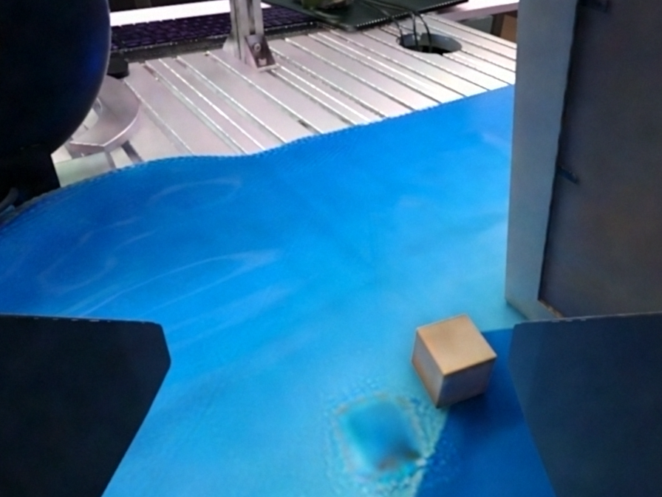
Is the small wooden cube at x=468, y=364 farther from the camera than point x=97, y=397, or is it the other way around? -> The small wooden cube at x=468, y=364.
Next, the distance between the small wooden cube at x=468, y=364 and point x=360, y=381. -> ~5.8 cm.
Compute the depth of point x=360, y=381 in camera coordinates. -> ~25.8 cm.
